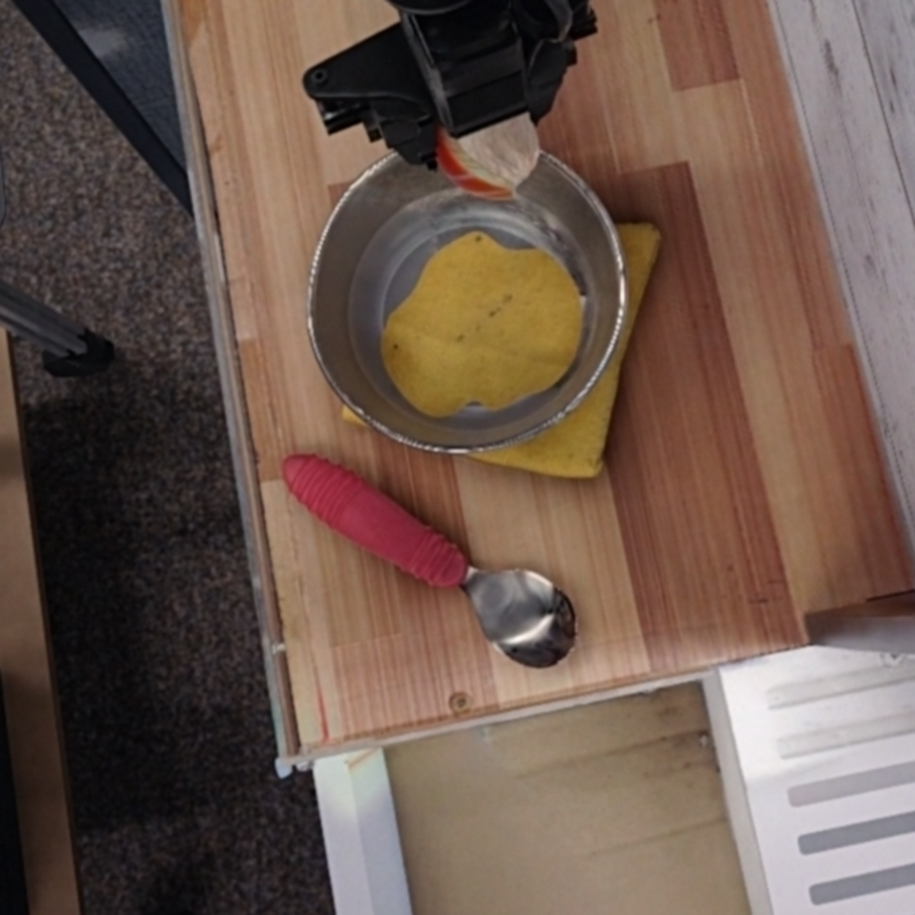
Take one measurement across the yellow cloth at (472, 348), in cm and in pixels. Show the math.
Actual size ≈ 8.0 cm
Opposite edges: (426, 413), (544, 250)
Size in the image = sqrt((544 - 426)^2 + (413 - 250)^2) = 201 px
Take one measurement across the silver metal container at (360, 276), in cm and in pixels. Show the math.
Actual size ≈ 11.8 cm
Opposite edges: (306, 303), (627, 300)
Size in the image = sqrt((627 - 306)^2 + (303 - 300)^2) = 321 px
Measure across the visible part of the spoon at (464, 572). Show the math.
Actual size ≈ 13.1 cm
Opposite edges: (298, 453), (572, 650)
Size in the image = sqrt((572 - 298)^2 + (650 - 453)^2) = 337 px
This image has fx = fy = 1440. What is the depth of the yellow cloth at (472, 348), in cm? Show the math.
Distance from the camera = focal length * actual size / size in the image = 1440 * 8.0 / 201 = 57.3 cm
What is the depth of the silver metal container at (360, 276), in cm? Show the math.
Distance from the camera = focal length * actual size / size in the image = 1440 * 11.8 / 321 = 52.9 cm
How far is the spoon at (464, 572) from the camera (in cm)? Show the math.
Distance from the camera = focal length * actual size / size in the image = 1440 * 13.1 / 337 = 56.0 cm
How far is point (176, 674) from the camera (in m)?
1.069
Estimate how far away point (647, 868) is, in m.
0.636
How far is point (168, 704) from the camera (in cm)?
106.5
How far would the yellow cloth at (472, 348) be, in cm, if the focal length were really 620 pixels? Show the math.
Distance from the camera = focal length * actual size / size in the image = 620 * 8.0 / 201 = 24.7 cm
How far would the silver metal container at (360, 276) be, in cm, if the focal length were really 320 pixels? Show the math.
Distance from the camera = focal length * actual size / size in the image = 320 * 11.8 / 321 = 11.8 cm
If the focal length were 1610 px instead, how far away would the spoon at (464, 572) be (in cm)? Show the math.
Distance from the camera = focal length * actual size / size in the image = 1610 * 13.1 / 337 = 62.6 cm
